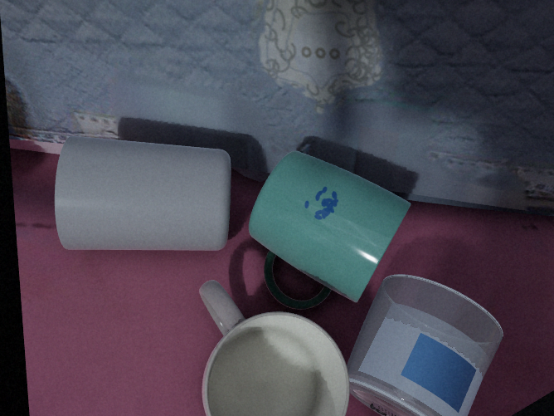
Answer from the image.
Which is closer to the camera if you compare the clear glass at (x=420, y=343) and the white mug at (x=261, y=364)?
Answer:
clear glass
How far is the plain white cup at (x=182, y=188) from where the picture was taken? Report lengths in centimetres. Number only.
Answer:
34.9
how far away is the teal green cup at (x=335, y=250) from the camera in this shot
Report lengths in centimetres. Number only.
Answer:
33.9
How far away from the viewer does the spot at pixel (x=168, y=169) sit? Report lengths in centimetres. Number only.
Answer:
35.2
If I'm looking through this camera, how far away is the spot at pixel (x=140, y=377)? Report lengths in centimetres. Number only.
Answer:
37.6
What's the z-distance of the spot at pixel (x=228, y=281) from the camera? Report lengths in centimetres. Number only.
Answer:
40.6
What's the range from the camera to the spot at pixel (x=121, y=157)? Report lengths in centimetres. Number only.
Answer:
35.2
